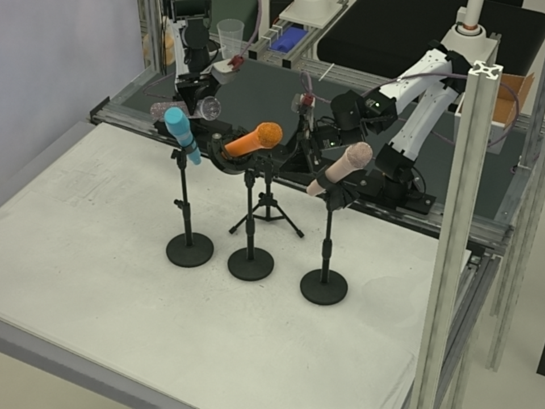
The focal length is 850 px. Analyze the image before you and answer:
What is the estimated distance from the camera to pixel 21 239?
2061mm

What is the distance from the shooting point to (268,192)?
2.047 metres

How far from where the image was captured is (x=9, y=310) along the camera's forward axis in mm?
1883

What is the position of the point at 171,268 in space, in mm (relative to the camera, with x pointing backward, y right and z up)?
(-1987, -235, -150)

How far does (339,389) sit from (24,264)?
0.803 meters

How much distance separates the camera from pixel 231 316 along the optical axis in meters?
1.875

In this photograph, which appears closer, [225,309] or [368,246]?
[225,309]

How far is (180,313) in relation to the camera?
6.168 ft

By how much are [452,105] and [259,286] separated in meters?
0.911

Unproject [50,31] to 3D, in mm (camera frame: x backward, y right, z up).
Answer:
(-2222, -578, 451)

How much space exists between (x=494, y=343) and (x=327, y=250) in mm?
1035

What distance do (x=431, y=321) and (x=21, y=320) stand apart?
1050 millimetres

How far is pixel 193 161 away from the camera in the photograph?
192.1 centimetres

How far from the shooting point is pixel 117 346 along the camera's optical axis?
180.5 centimetres

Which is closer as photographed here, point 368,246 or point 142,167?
point 368,246

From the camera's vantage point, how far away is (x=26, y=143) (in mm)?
2268

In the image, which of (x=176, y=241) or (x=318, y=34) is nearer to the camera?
(x=176, y=241)
